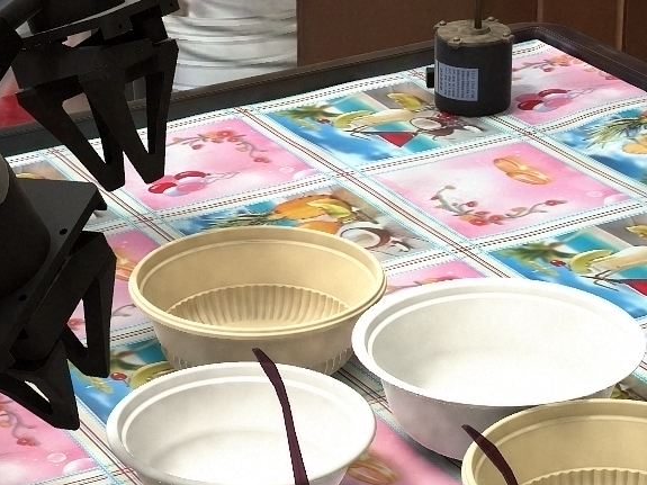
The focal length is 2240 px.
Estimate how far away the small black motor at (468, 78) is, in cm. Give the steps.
Actual size ≈ 7.1 cm
Edge pixels: (466, 116), (472, 20)
Size in pixels = √((472 - 466)² + (116 - 20)²) = 96 px
Distance = focal length × actual size / size in pixels = 2240 × 7.1 / 96 = 165.7 cm
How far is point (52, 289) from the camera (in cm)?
100.1
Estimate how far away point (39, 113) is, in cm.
128.4
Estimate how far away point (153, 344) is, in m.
1.310
